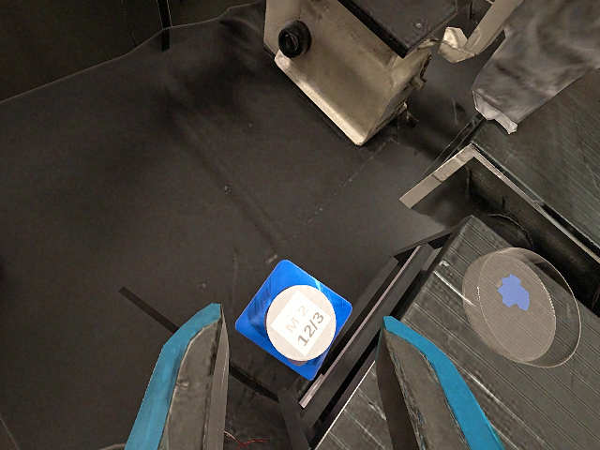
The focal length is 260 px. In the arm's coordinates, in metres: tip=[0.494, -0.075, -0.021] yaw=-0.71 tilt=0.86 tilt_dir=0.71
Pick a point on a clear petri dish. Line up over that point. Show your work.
Clear petri dish: pixel (501, 285)
Going straight down, the gripper lands at: (295, 323)
Gap right in the picture ~ 0.186 m
Gap up in the picture ~ 0.027 m
Picture right, in the arm's axes = (cos(yaw), sin(yaw)) = (cos(-0.71), sin(-0.71)) = (0.758, -0.652)
Picture up, in the arm's axes = (-sin(yaw), cos(yaw)) = (0.652, 0.758)
Move = gap right * picture right + gap up * picture up = 0.186 * (0.758, -0.652) + 0.027 * (0.652, 0.758) = (0.159, -0.101) m
Target = tip + move = (0.494, -0.075) + (0.159, -0.101) = (0.653, -0.176) m
Distance to move = sqrt(0.159**2 + (-0.101)**2) = 0.188 m
Lined up before the move (within 0.02 m)? 0.188 >= 0.02, so no
